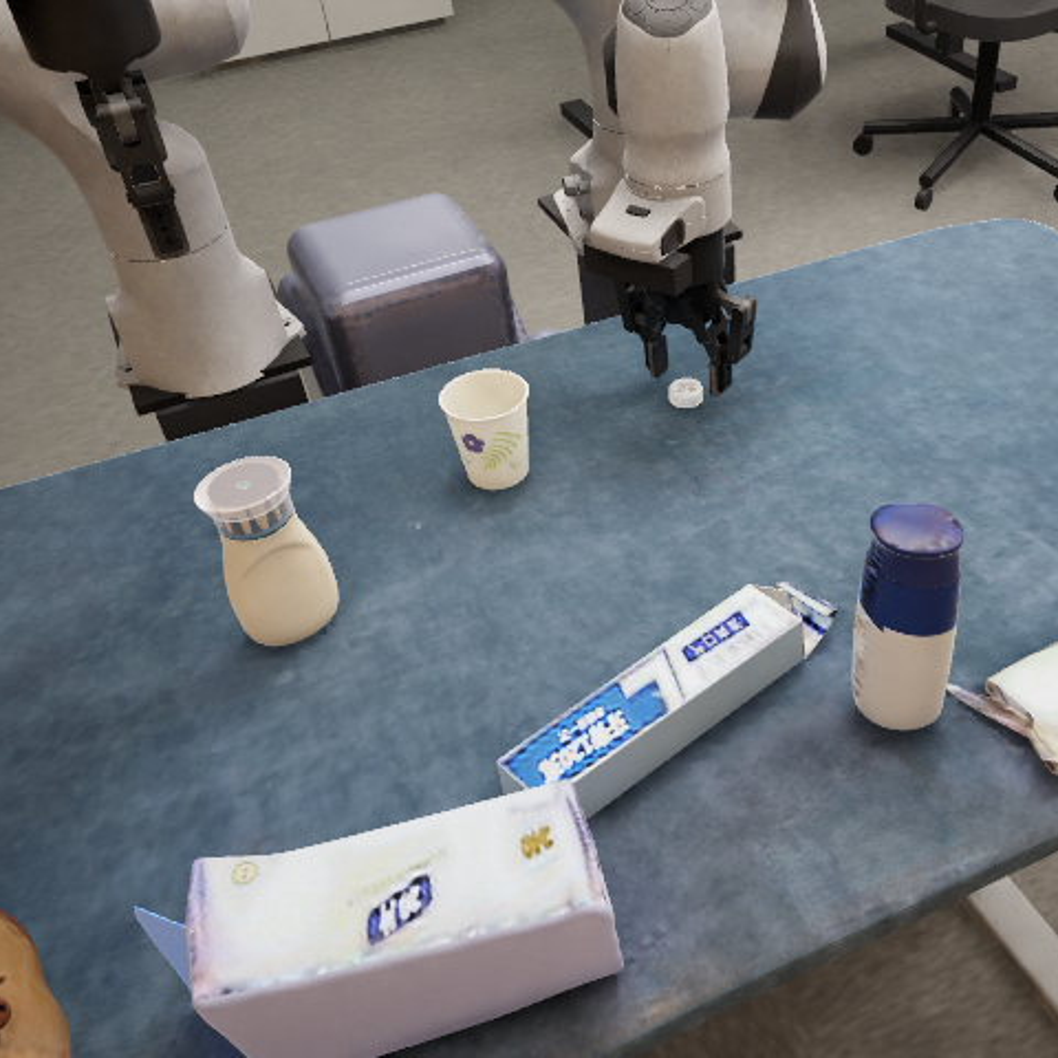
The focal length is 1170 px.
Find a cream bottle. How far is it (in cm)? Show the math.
Position in the image: (258, 583)
Edges: (229, 597), (330, 564)
Size in the image = sqrt((330 - 229)^2 + (597 - 564)^2) = 106 px
Physical size ≈ 7.4 cm
Depth = focal length * physical size / size in the image = 1170 * 7.4 / 106 = 81.7 cm
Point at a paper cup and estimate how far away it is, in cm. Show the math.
Position in the image: (488, 433)
Edges: (483, 370), (483, 488)
Size in the image = 488 - 370 = 118 px
Physical size ≈ 10.3 cm
Depth = focal length * physical size / size in the image = 1170 * 10.3 / 118 = 102.1 cm
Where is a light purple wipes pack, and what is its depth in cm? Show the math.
Position in the image: (318, 918)
Edges: (183, 980), (606, 889)
Size in the image = sqrt((606 - 183)^2 + (980 - 889)^2) = 433 px
Physical size ≈ 21.2 cm
Depth = focal length * physical size / size in the image = 1170 * 21.2 / 433 = 57.3 cm
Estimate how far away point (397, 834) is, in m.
0.644
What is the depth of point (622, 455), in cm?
105.0
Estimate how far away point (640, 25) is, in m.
0.861
